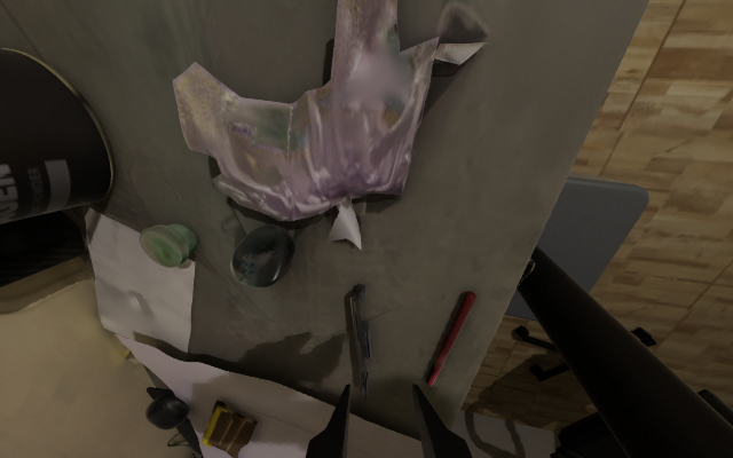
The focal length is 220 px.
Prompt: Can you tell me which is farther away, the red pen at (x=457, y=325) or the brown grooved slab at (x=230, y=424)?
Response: The brown grooved slab

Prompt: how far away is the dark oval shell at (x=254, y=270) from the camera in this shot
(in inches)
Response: 7.0in

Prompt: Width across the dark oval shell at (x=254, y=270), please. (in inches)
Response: 2.2in

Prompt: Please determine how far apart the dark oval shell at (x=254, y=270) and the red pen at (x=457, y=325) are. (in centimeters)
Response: 18.3cm

